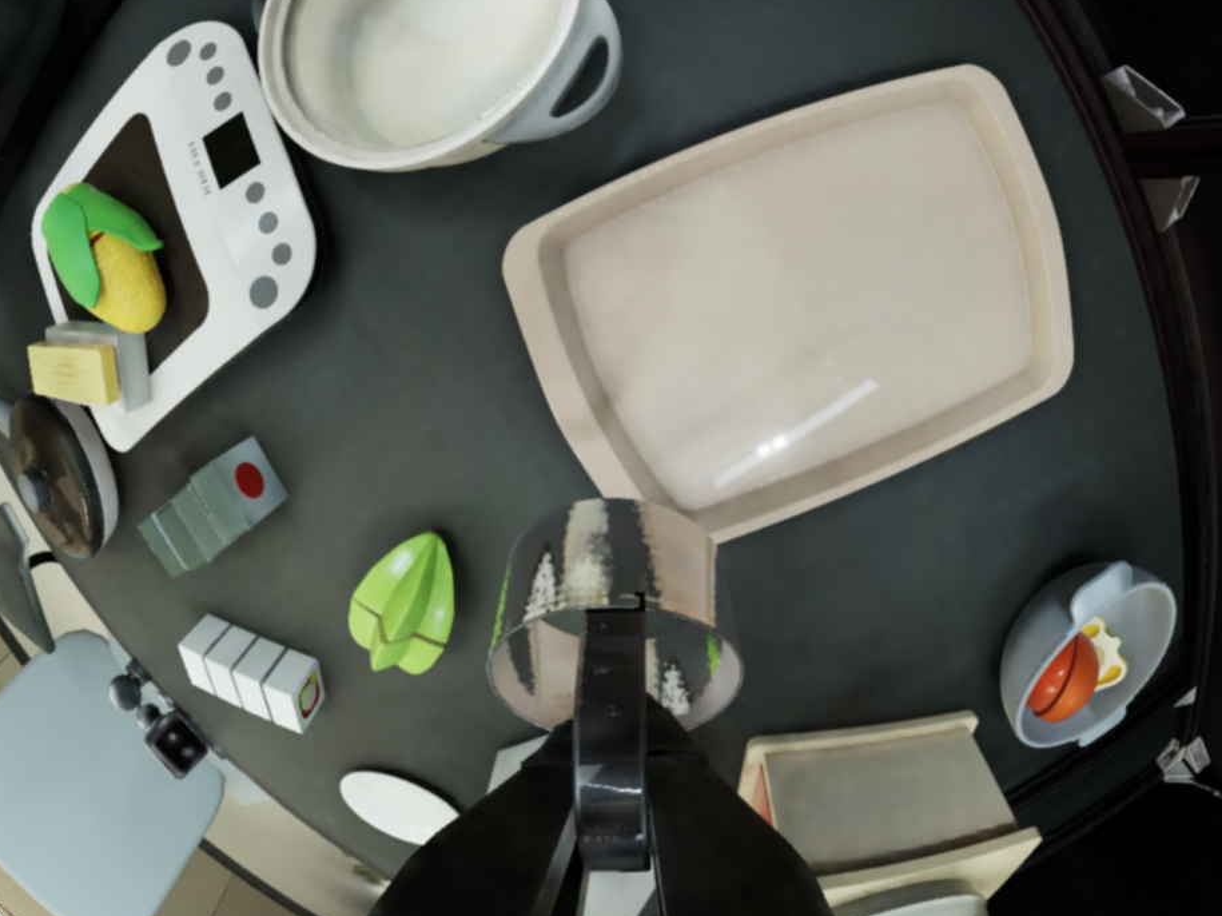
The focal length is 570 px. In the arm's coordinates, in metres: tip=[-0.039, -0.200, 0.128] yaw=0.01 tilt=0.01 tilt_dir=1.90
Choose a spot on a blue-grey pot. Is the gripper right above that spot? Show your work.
Blue-grey pot: pixel (1146, 606)
Going straight down, the gripper lands at: (638, 490)
Offset right in the picture ≈ 0.302 m
Offset up in the picture ≈ -0.081 m
Picture right, in the arm's axes = (cos(yaw), sin(yaw)) = (cos(0.01), sin(0.01)) = (1.000, 0.010)
Picture up, in the arm's axes = (-sin(yaw), cos(yaw)) = (-0.010, 1.000)
Move = offset right × picture right + offset up × picture up = 0.302 × (1.000, 0.010) + (-0.081) × (-0.010, 1.000) = (0.303, -0.078) m
New position = tip + move = (-0.039, -0.200) + (0.303, -0.078) = (0.264, -0.278) m
Distance to move = √(0.303² + (-0.078)²) = 0.313 m
Lined up (within 0.02 m)? 0.313 ≥ 0.02, so no
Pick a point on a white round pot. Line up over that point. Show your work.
White round pot: pixel (456, 2)
Going straight down, the gripper lands at: (638, 490)
Offset right in the picture ≈ -0.073 m
Offset up in the picture ≈ 0.201 m
Picture right, in the arm's axes = (cos(yaw), sin(yaw)) = (cos(0.01), sin(0.01)) = (1.000, 0.010)
Picture up, in the arm's axes = (-sin(yaw), cos(yaw)) = (-0.010, 1.000)
Move = offset right × picture right + offset up × picture up = -0.073 × (1.000, 0.010) + 0.201 × (-0.010, 1.000) = (-0.075, 0.200) m
New position = tip + move = (-0.039, -0.200) + (-0.075, 0.200) = (-0.114, 0.000) m
Distance to move = √((-0.075)² + 0.200²) = 0.214 m
Lined up already (within 0.02 m)? 0.214 ≥ 0.02, so no
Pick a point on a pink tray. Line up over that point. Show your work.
Pink tray: pixel (934, 303)
Going straight down, the gripper lands at: (638, 490)
Offset right in the picture ≈ 0.122 m
Offset up in the picture ≈ 0.078 m
Picture right, in the arm's axes = (cos(yaw), sin(yaw)) = (cos(0.01), sin(0.01)) = (1.000, 0.010)
Picture up, in the arm's axes = (-sin(yaw), cos(yaw)) = (-0.010, 1.000)
Move = offset right × picture right + offset up × picture up = 0.122 × (1.000, 0.010) + 0.078 × (-0.010, 1.000) = (0.121, 0.079) m
New position = tip + move = (-0.039, -0.200) + (0.121, 0.079) = (0.082, -0.121) m
Distance to move = √(0.121² + 0.079²) = 0.145 m
Lined up already (within 0.02 m)? 0.145 ≥ 0.02, so no
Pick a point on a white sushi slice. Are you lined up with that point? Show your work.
White sushi slice: pixel (261, 664)
Going straight down, the gripper lands at: (638, 490)
Offset right in the picture ≈ -0.225 m
Offset up in the picture ≈ -0.121 m
Picture right, in the arm's axes = (cos(yaw), sin(yaw)) = (cos(0.01), sin(0.01)) = (1.000, 0.010)
Picture up, in the arm's axes = (-sin(yaw), cos(yaw)) = (-0.010, 1.000)
Move = offset right × picture right + offset up × picture up = -0.225 × (1.000, 0.010) + (-0.121) × (-0.010, 1.000) = (-0.224, -0.123) m
New position = tip + move = (-0.039, -0.200) + (-0.224, -0.123) = (-0.263, -0.323) m
Distance to move = √((-0.224)² + (-0.123)²) = 0.256 m
Lined up (within 0.02 m)? 0.256 ≥ 0.02, so no
